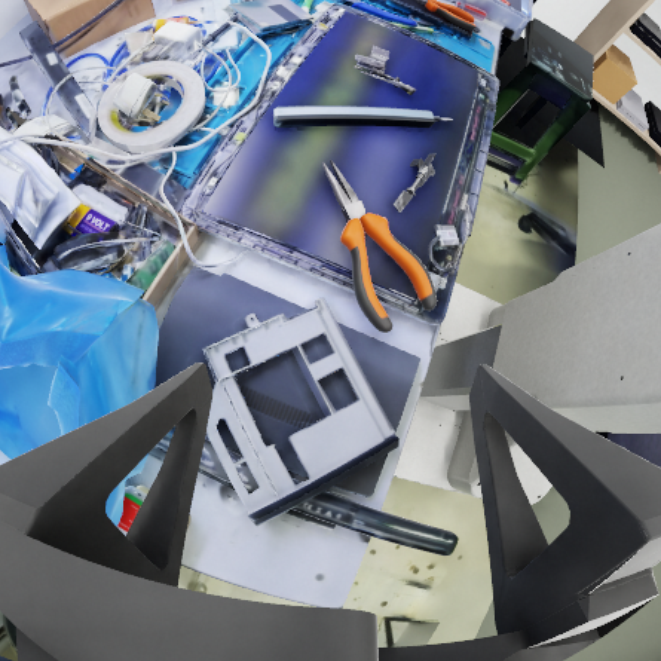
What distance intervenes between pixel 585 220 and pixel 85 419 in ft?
6.086

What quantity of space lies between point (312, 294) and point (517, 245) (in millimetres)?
1234

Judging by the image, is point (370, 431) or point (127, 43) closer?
point (370, 431)

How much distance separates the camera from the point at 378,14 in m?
0.403

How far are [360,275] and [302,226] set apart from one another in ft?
0.229

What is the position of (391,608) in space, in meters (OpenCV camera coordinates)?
(0.178, 0.887, 0.987)

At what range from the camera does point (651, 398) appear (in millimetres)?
239

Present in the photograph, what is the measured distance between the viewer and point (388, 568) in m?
1.013

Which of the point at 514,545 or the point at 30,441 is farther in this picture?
the point at 30,441

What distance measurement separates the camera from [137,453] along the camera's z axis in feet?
0.245

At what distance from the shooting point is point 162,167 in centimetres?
32.7

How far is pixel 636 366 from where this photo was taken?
0.870ft

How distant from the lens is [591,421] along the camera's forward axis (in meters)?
0.372

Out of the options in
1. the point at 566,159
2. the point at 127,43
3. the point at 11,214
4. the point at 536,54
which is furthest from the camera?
the point at 566,159

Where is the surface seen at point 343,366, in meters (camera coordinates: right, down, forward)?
(0.011, 0.029, 0.311)

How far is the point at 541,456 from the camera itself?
0.228ft

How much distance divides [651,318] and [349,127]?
0.353 m

